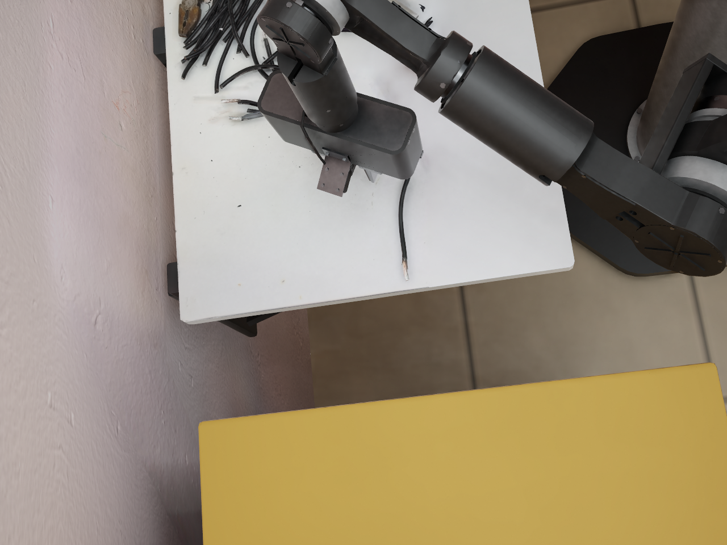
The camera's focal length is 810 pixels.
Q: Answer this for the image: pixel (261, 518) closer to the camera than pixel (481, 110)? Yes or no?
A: No.
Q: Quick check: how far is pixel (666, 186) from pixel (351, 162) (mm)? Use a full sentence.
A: The actual distance between pixel (666, 186) and pixel (351, 162) is close to 300 mm.
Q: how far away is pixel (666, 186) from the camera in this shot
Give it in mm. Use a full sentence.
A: The depth of pixel (666, 186) is 611 mm.
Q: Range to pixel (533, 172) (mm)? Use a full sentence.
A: The photo places pixel (533, 172) at a depth of 614 mm.
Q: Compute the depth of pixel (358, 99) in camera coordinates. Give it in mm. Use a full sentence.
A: In camera coordinates, pixel (358, 99) has a depth of 726 mm.
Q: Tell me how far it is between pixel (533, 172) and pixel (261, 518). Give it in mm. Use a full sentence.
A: The estimated distance from pixel (261, 518) to pixel (533, 172) is 391 mm.
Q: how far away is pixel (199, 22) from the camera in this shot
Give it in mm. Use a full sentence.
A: The distance between the lens and pixel (199, 22) is 986 mm.
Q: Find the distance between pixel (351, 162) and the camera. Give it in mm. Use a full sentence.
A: The range from the camera to pixel (351, 162) is 785 mm.
